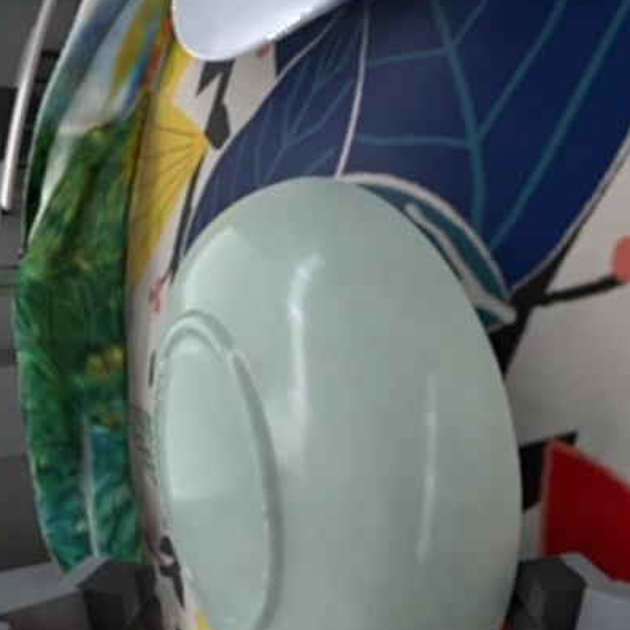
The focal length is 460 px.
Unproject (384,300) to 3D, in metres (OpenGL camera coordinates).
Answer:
(0.014, 0.003, -0.090)

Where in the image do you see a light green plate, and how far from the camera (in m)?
(392, 411), 0.081 m

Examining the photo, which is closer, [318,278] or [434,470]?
[434,470]

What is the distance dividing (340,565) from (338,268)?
6.1 centimetres

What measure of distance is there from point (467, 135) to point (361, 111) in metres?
0.04

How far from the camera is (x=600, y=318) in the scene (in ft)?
0.30

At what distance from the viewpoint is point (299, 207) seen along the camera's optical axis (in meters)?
0.12

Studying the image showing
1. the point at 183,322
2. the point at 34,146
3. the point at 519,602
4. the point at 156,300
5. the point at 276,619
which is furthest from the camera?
the point at 34,146

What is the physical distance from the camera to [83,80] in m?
0.30

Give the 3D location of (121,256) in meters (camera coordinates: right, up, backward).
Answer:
(-0.136, 0.045, -0.307)

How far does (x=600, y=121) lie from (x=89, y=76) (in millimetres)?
343

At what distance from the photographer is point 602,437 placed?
8.9 centimetres

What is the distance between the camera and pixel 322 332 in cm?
9.2

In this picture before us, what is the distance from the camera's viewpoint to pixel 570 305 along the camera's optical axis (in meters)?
0.10

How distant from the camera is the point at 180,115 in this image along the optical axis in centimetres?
25.7

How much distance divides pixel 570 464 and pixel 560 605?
4.0cm

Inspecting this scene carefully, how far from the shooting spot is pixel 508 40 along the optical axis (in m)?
0.11
